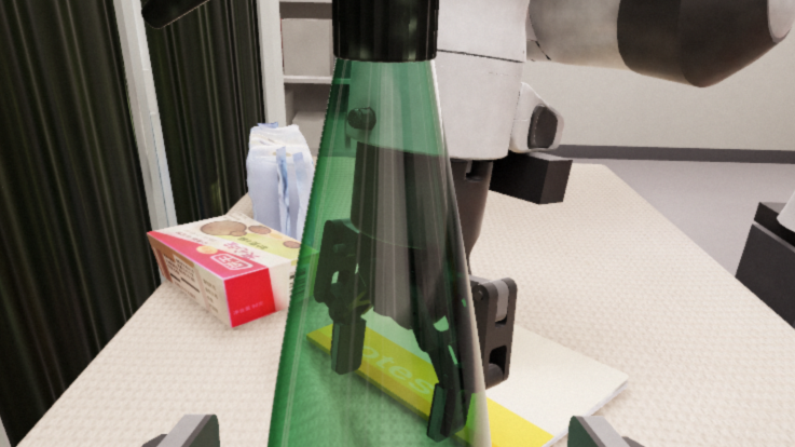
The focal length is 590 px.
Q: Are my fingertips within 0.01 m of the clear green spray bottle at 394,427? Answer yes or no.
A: no
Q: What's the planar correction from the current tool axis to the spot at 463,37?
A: 0.032 m right, 0.126 m up
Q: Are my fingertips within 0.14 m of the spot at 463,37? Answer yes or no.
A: no
